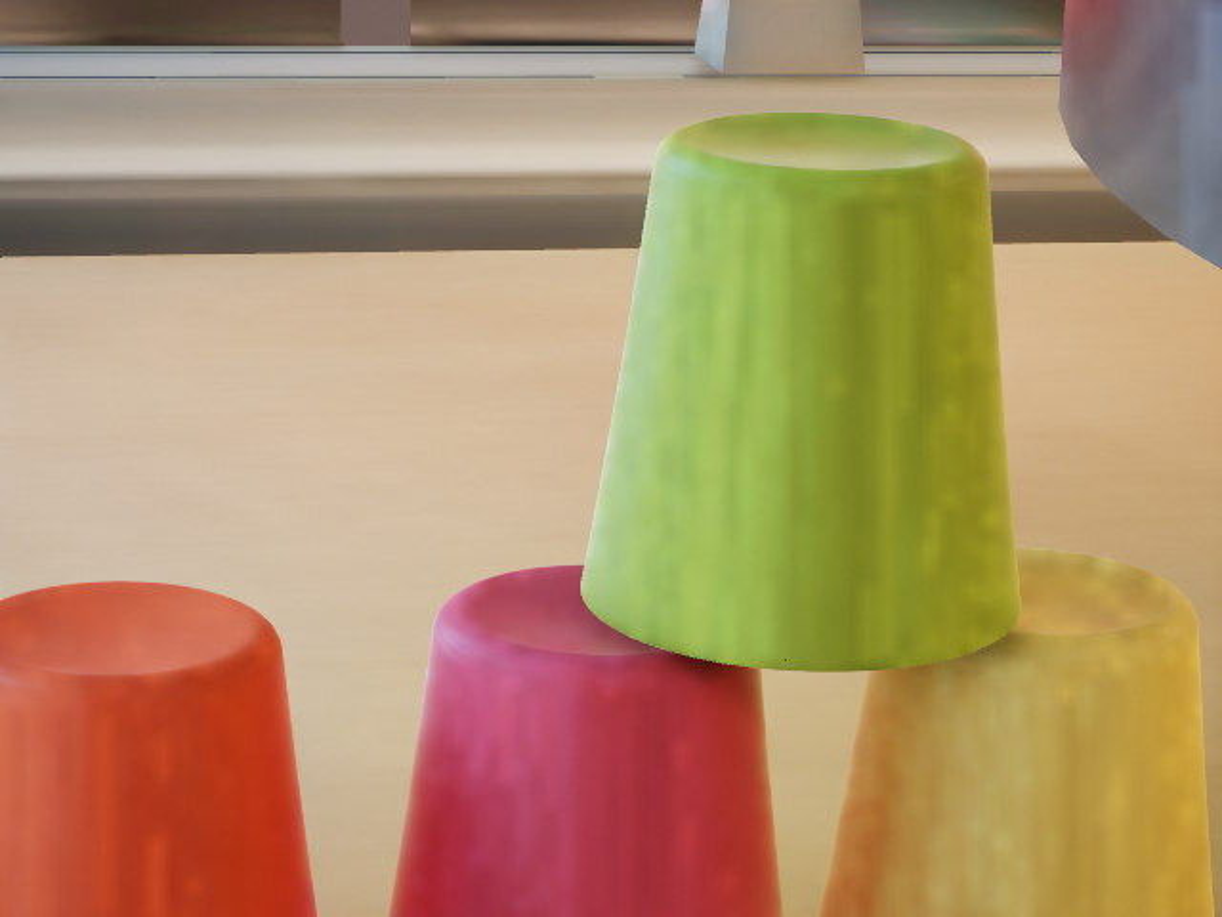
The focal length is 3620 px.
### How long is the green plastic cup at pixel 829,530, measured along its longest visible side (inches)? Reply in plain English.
Measured end to end, the green plastic cup at pixel 829,530 is approximately 3.8 in.

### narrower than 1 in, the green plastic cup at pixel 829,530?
No

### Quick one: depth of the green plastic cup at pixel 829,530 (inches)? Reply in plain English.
The green plastic cup at pixel 829,530 has a depth from the camera of 23.1 in.

